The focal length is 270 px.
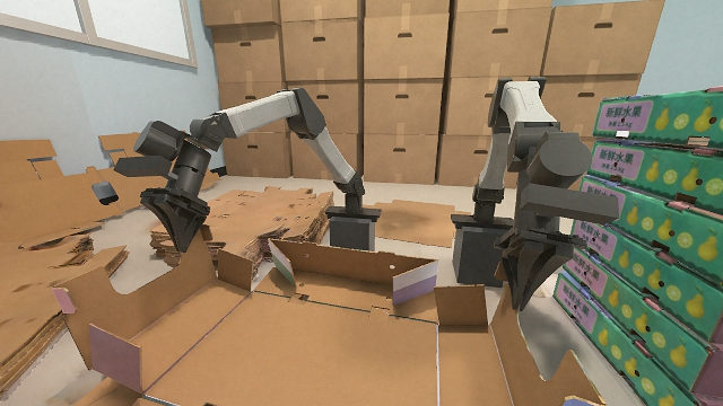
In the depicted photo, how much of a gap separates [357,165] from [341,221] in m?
1.427

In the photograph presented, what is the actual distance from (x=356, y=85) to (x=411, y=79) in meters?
0.418

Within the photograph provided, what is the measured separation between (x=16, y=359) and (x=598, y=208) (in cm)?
109.5

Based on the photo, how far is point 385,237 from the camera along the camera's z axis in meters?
1.241

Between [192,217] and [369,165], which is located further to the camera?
[369,165]

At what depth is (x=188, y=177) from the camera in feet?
1.731

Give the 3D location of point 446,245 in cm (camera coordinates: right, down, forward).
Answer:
(36.8, 18.3, 116.8)

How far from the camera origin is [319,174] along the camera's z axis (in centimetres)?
236.0

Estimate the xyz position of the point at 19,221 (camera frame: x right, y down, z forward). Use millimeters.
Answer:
(-1414, 77, 1122)

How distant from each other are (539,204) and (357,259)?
374 millimetres

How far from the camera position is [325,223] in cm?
131.6

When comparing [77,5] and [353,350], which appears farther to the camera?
[77,5]

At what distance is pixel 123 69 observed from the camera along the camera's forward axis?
159.8 centimetres

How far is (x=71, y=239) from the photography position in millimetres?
1050

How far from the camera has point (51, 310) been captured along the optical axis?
0.692 metres

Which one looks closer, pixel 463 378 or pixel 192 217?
pixel 463 378

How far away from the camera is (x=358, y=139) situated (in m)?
2.272
